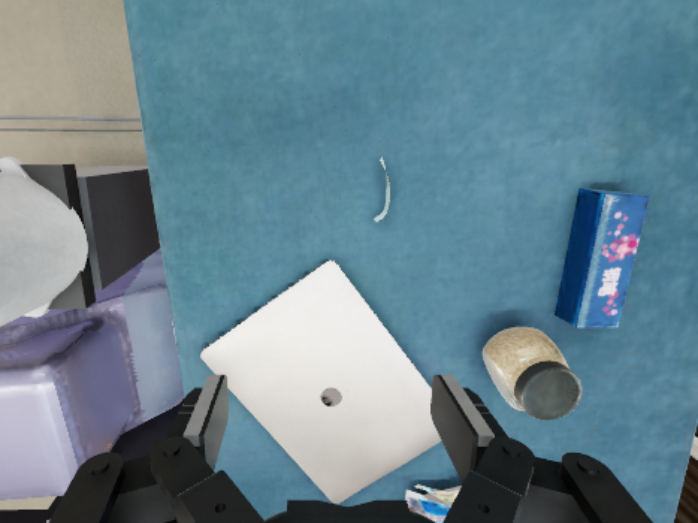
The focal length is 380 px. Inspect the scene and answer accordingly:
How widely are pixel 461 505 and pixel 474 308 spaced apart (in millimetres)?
435

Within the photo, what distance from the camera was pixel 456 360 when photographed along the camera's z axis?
0.531m

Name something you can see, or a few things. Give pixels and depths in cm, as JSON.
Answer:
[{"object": "silver laptop", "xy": [366, 380], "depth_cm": 50.8}, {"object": "clear jar", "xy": [511, 348], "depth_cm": 46.5}, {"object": "blue long box", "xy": [597, 211], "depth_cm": 46.1}]

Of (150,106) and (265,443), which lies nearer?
(150,106)

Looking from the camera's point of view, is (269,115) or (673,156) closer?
(269,115)

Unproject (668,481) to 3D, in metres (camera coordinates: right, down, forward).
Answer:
(0.456, 0.319, 0.636)

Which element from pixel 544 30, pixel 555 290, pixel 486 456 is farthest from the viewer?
pixel 555 290

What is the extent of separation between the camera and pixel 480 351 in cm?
53.1

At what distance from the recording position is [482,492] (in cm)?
10.0

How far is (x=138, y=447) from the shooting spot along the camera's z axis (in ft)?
2.177

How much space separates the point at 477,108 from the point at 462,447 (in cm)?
39.6

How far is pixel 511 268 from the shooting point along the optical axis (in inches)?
19.76

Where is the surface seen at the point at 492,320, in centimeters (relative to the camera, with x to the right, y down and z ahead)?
(17.7, 7.4, 52.0)

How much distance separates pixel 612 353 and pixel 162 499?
601 mm

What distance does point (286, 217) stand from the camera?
0.443 m

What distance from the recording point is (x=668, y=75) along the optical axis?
0.458 metres

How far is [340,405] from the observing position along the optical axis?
0.513m

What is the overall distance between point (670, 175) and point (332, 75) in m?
0.412
